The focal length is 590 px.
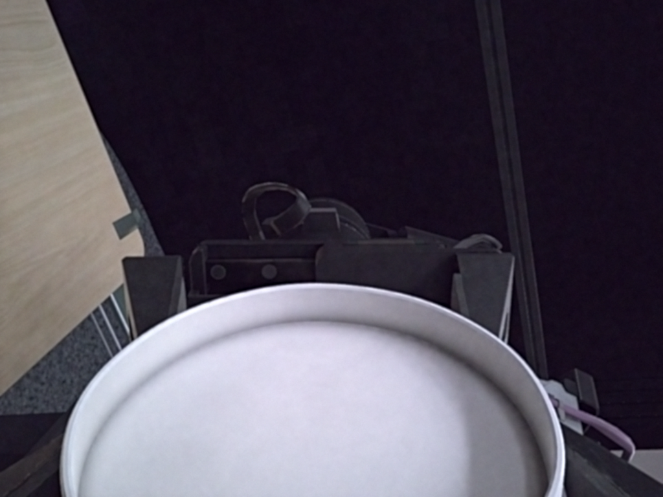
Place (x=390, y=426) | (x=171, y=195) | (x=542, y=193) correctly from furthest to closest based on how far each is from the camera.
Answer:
(x=171, y=195), (x=542, y=193), (x=390, y=426)

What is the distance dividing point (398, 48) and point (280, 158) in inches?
18.57

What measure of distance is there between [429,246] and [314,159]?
1560 millimetres

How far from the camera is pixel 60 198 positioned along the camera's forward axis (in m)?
0.551

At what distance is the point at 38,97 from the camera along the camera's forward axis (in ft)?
1.773

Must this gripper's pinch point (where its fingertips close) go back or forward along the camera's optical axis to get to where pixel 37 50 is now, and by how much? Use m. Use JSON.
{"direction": "forward", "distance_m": 0.452}

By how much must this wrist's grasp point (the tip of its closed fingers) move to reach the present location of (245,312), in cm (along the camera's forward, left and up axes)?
(0.4, 1.1, 2.3)

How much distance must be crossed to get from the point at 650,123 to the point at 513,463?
1681 mm

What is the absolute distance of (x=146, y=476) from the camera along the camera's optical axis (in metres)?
0.071

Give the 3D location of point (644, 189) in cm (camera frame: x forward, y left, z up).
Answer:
(158.9, -84.1, 15.7)

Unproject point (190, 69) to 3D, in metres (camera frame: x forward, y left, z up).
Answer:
(1.667, 0.397, 0.505)

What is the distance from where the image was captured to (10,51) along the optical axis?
51.6 cm

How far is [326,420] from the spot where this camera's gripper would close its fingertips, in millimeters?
19

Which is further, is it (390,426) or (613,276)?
(613,276)

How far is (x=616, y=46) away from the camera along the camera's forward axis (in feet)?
4.773

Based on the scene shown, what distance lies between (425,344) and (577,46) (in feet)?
5.213

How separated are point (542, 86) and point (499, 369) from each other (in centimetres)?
160.0

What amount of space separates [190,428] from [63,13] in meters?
1.727

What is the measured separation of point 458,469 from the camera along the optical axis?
72mm

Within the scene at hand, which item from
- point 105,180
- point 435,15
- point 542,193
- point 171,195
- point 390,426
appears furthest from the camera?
point 171,195

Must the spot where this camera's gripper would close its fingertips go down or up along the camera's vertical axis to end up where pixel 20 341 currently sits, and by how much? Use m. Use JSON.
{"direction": "down", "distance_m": 0.043}

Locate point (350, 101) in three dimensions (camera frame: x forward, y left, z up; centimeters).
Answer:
(166.0, -5.4, 41.2)

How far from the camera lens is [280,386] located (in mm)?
87

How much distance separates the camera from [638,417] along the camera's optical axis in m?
1.477

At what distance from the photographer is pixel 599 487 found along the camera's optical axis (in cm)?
6.9

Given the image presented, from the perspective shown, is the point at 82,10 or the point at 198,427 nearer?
the point at 198,427

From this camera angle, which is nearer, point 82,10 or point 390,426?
point 390,426
